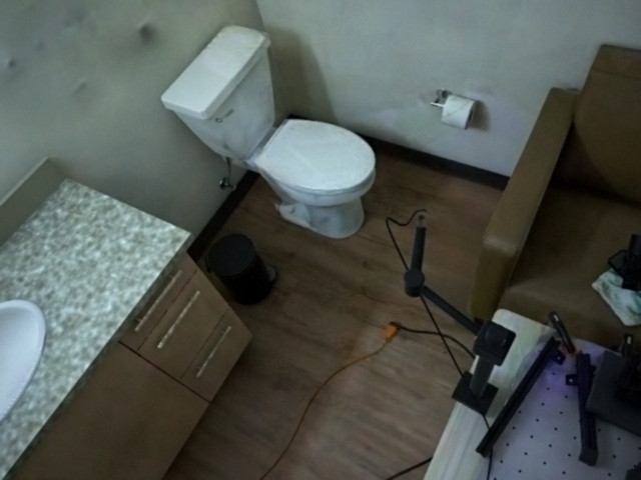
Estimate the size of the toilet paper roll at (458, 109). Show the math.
Actual size ≈ 11.6 cm
Opposite edges: (454, 126), (462, 98)
Apparent size = √((462 − 454)² + (126 − 98)²) = 29 px
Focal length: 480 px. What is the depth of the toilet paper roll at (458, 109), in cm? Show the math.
Distance = focal length × actual size / apparent size = 480 × 11.6 / 29 = 192.0 cm
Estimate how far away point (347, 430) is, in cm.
187.2
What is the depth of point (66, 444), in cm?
129.3
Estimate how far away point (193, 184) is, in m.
2.206
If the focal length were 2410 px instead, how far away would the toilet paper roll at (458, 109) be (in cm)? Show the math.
Distance = focal length × actual size / apparent size = 2410 × 11.6 / 29 = 964.0 cm
